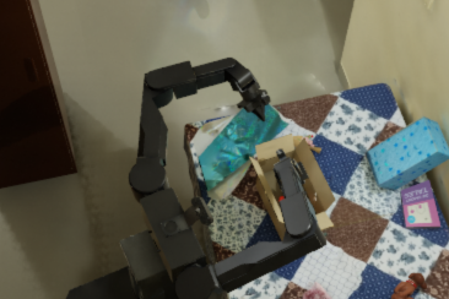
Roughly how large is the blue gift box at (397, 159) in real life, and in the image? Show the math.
Real size ≈ 29.1 cm
Opposite edges: (373, 174), (442, 133)
Apparent size = sqrt((442 - 373)^2 + (174 - 133)^2) = 80 px
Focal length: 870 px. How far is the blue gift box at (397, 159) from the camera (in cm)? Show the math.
Distance = focal length * real size / apparent size = 870 * 29.1 / 80 = 316.5 cm
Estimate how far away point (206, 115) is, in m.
4.205
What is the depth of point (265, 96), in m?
2.973
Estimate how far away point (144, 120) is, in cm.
288.4
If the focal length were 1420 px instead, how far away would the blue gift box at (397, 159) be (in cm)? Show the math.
Distance = focal length * real size / apparent size = 1420 * 29.1 / 80 = 516.5 cm
